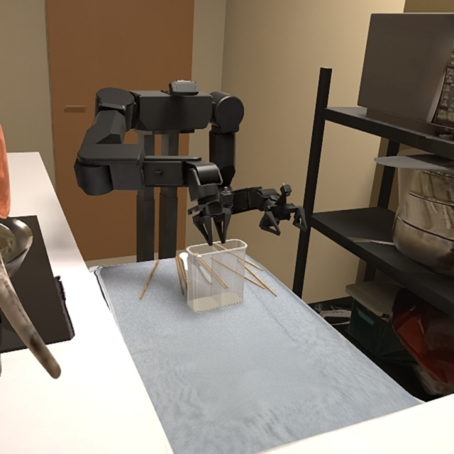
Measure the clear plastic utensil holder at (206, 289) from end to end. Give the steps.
Real size ≈ 17.1 cm
Edge pixels: (216, 241), (218, 308)
Size in the image = √((218 − 216)² + (308 − 241)²) = 67 px
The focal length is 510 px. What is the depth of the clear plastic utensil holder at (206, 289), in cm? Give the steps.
Distance from the camera = focal length × real size / size in the image = 510 × 17.1 / 67 = 130.2 cm
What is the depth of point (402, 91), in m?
1.39
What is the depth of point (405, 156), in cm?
141.4
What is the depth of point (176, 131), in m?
1.85
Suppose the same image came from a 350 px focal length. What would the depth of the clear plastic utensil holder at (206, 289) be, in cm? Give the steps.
Distance from the camera = focal length × real size / size in the image = 350 × 17.1 / 67 = 89.3 cm
